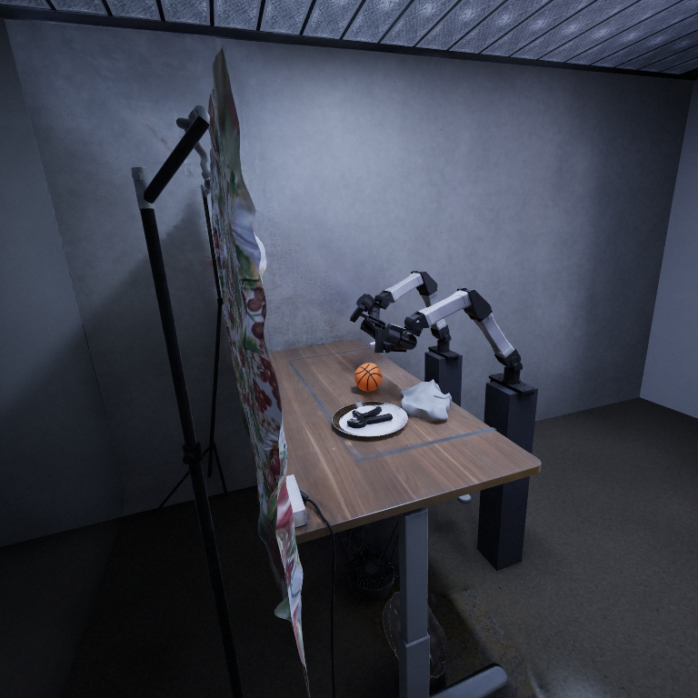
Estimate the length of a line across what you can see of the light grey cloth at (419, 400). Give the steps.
Physical size ~ 18.2 cm
Opposite edges: (400, 402), (451, 398)
Size in the image = sqrt((451 - 400)**2 + (402 - 398)**2) = 51 px
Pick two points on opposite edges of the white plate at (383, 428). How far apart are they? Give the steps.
Physical size ~ 26.3 cm
Opposite edges: (331, 418), (408, 418)
Size in the image = 408 - 331 = 77 px
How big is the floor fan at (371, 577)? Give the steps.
Physical size ~ 20.9 cm
Opposite edges: (347, 577), (394, 577)
Size in the image = 394 - 347 = 47 px
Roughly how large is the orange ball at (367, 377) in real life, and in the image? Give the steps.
Physical size ~ 11.5 cm
Opposite edges: (358, 387), (378, 367)
Size in the image = sqrt((378 - 358)**2 + (387 - 367)**2) = 28 px
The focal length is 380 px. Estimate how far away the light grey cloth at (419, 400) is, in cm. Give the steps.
Depth = focal length * physical size / size in the image = 380 * 18.2 / 51 = 135.6 cm
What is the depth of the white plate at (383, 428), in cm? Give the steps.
Depth = focal length * physical size / size in the image = 380 * 26.3 / 77 = 129.8 cm
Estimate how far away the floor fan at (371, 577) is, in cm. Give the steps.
Depth = focal length * physical size / size in the image = 380 * 20.9 / 47 = 169.0 cm
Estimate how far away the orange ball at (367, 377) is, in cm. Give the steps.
Depth = focal length * physical size / size in the image = 380 * 11.5 / 28 = 156.1 cm
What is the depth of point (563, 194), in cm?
258.6
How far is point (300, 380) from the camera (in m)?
1.743
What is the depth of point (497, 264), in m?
2.565
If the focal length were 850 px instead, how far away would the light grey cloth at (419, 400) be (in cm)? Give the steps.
Depth = focal length * physical size / size in the image = 850 * 18.2 / 51 = 303.3 cm
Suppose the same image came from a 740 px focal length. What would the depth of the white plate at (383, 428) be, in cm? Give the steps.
Depth = focal length * physical size / size in the image = 740 * 26.3 / 77 = 252.8 cm
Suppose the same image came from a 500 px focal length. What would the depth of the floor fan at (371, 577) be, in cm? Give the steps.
Depth = focal length * physical size / size in the image = 500 * 20.9 / 47 = 222.3 cm
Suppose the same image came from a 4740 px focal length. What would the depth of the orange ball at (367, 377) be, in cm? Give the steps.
Depth = focal length * physical size / size in the image = 4740 * 11.5 / 28 = 1946.8 cm
